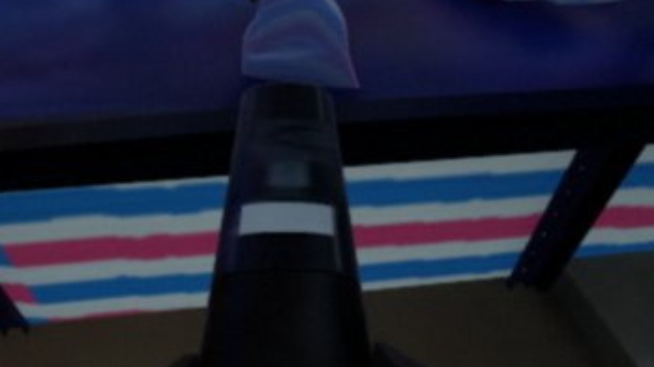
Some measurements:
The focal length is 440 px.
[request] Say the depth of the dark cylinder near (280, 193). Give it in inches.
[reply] about 5.1 in
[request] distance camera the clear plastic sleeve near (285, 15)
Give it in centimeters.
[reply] about 24.4 cm
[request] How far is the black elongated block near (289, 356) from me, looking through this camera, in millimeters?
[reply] about 89 mm
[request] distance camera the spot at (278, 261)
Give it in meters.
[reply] about 0.110 m
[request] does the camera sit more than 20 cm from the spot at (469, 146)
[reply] yes
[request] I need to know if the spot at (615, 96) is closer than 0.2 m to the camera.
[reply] no
